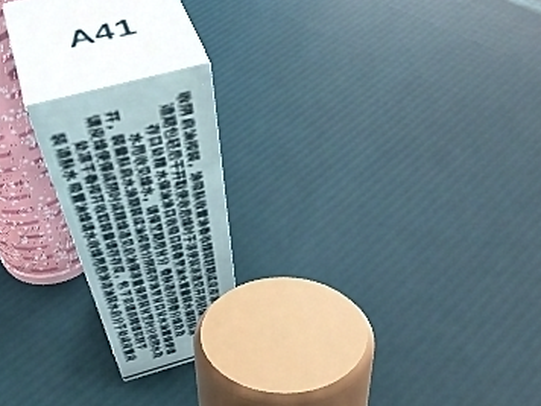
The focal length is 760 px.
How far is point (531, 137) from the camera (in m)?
0.179
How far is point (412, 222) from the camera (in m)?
0.165
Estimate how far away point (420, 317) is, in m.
0.150
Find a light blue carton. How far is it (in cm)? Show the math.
Location: (102, 58)
Edge pixels: (56, 195), (220, 144)
Apparent span = √((220 − 56)² + (195 − 144)²) = 172 px
Actual span ≈ 2.4 cm
Distance from the camera = focal length × actual span / apparent span = 760 × 2.4 / 172 = 10.6 cm
